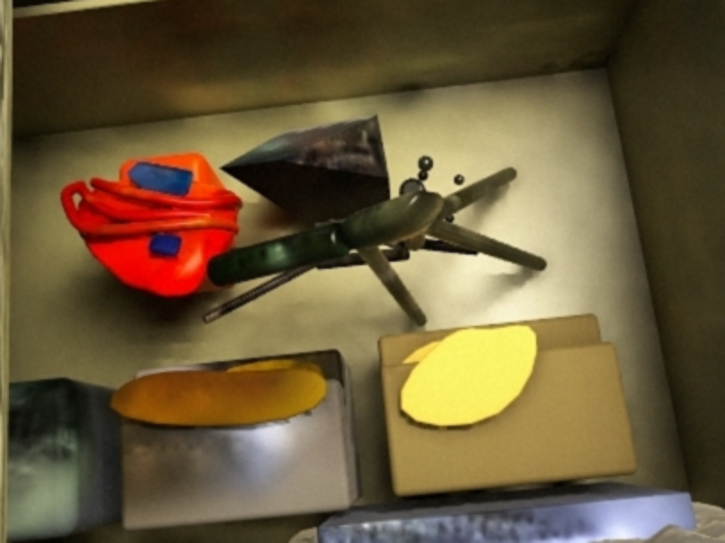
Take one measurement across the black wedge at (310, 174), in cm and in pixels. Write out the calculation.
Actual size ~ 9.0 cm
Endpoints: (248, 186), (386, 161)
Size in the image = sqrt((386 - 248)**2 + (186 - 161)**2) = 140 px
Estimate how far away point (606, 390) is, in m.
0.447
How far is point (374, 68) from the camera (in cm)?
59.0
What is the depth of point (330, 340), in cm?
58.8
